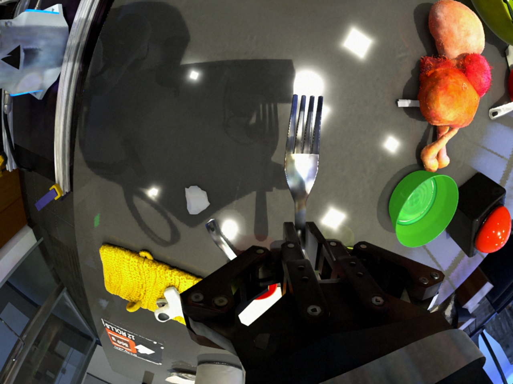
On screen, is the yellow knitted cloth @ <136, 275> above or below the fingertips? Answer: below
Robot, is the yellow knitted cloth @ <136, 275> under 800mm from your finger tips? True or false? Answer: true
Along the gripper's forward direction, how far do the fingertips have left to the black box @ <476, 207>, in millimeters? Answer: 50
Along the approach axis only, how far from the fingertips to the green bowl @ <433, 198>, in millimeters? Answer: 107
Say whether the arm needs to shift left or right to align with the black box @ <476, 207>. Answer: right
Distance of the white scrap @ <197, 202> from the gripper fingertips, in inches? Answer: 6.6
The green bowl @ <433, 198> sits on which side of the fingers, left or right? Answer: right
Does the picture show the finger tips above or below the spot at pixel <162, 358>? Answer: above
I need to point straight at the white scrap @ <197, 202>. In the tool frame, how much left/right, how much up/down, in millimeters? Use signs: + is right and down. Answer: -112, 13
